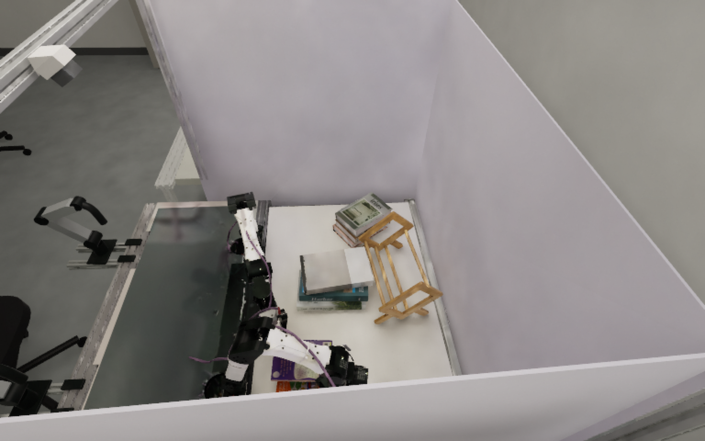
**I'd like the distance from the camera to the spot at pixel column 137, row 273.
A) 0.88 metres
B) 1.53 metres
C) 2.67 metres
D) 0.51 metres**
B

**Give an estimate of the distance between the wooden rack located at column 419, row 309 and the white book located at column 339, row 304.
A) 0.31 metres
B) 0.19 metres**
A

**If I drew a straight line from the grey book located at column 366, row 210 to the spot at pixel column 190, row 212, how long would it be?
A) 3.86 metres
B) 8.20 metres
C) 1.82 metres
D) 0.85 metres**
D

**What's the range from the camera to the grey book located at column 366, row 210?
A) 0.98 metres
B) 1.67 metres
C) 0.33 metres
D) 0.57 metres**
B

**So how far away from us is the white book located at column 339, row 304 in this picture?
A) 1.43 metres
B) 4.95 metres
C) 2.66 metres
D) 0.77 metres**
A

**2.8 metres — is the spot at pixel column 190, row 212 closer than that to the camera?
A) No
B) Yes**
B

**What's the range from the camera to the spot at pixel column 298, row 250?
A) 3.08 metres
B) 1.65 metres**
B

**Determine whether the wooden rack located at column 419, row 309 is located at a distance greater than 3 metres from the camera.
A) No
B) Yes**
A

